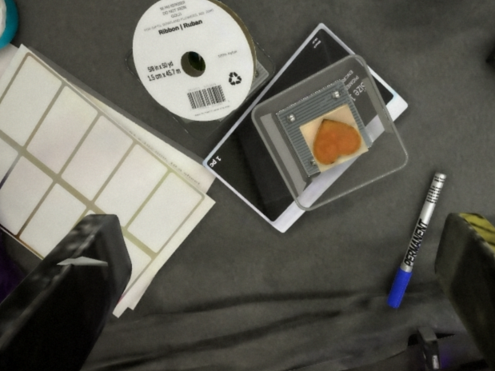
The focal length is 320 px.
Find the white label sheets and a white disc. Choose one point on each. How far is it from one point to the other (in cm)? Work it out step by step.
White label sheets: at (57, 153), depth ≈ 37.9 cm
White disc: at (198, 89), depth ≈ 27.0 cm
Gap across the image ≈ 20.1 cm
Depth gap = 37.9 − 27.0 = 10.9 cm
Total distance = √(gap across the image² + depth gap²) = √(20.1² + 10.9²) = 22.9 cm
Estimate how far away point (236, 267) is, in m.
0.396
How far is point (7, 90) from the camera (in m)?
0.369
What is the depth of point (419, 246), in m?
0.355
